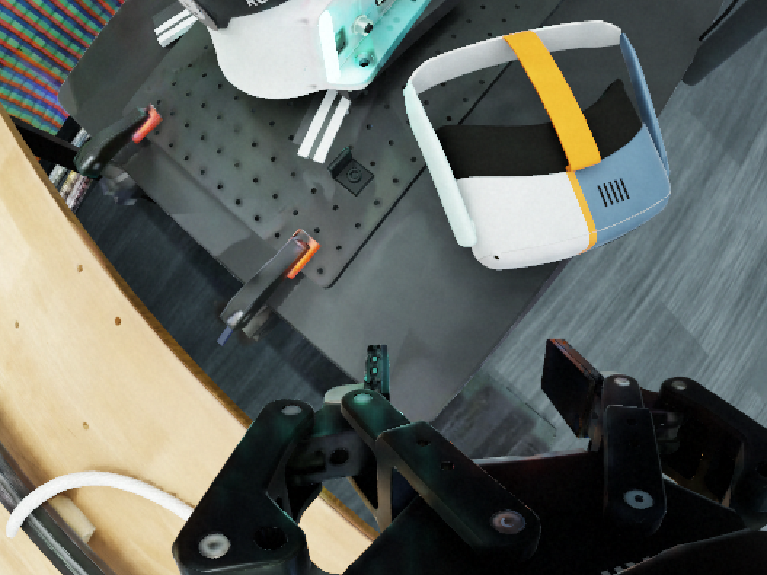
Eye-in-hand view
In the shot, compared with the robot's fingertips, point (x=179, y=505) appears lower.
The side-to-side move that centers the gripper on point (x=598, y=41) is 157 mm to the right.
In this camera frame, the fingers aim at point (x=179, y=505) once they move down.
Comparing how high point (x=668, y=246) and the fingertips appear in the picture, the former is higher.
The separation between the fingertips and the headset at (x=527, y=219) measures 158 mm.
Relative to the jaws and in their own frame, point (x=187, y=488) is 226 mm to the left, 231 mm down and 177 mm forward.
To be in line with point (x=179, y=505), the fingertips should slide 231 mm to the left.
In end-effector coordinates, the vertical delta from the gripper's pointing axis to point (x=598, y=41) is 191 mm up.
